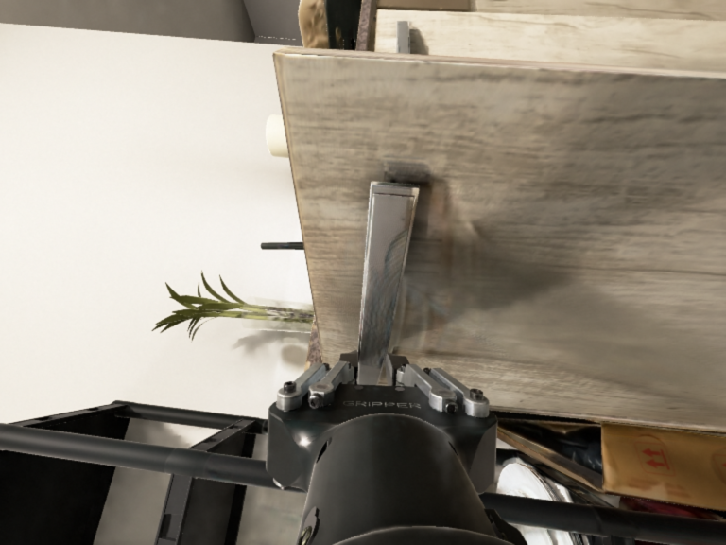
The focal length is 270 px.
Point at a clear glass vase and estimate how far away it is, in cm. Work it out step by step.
Location: (263, 312)
Edge pixels: (276, 330), (278, 299)
Apparent size = √((278 − 276)² + (330 − 299)²) = 31 px
Real size ≈ 7.2 cm
Distance = focal length × real size ÷ apparent size = 270 × 7.2 ÷ 31 = 62.7 cm
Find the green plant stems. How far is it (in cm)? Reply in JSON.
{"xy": [218, 308], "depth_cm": 61.9}
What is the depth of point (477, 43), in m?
0.473
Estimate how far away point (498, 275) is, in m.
0.173
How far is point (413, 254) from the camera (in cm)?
16.5
